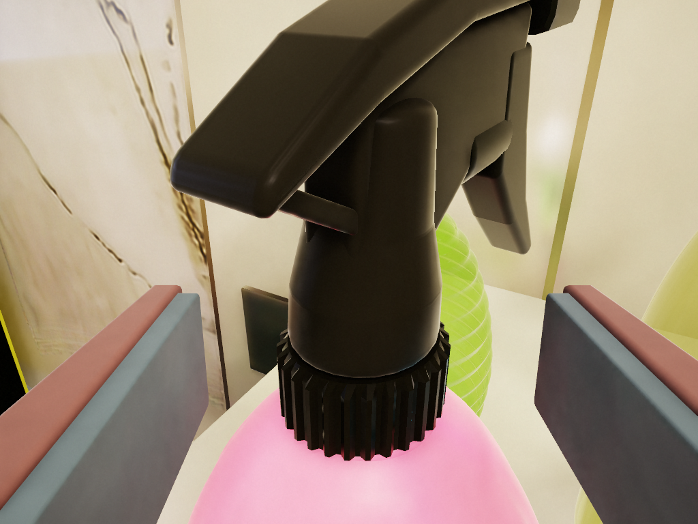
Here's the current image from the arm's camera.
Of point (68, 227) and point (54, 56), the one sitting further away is point (68, 227).
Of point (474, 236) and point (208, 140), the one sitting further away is point (474, 236).
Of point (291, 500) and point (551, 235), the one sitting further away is point (551, 235).
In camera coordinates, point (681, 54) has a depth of 11 inches.
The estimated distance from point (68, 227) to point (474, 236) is 19 inches.
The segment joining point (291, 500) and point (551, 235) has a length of 12 inches.
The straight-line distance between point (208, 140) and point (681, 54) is 12 inches.
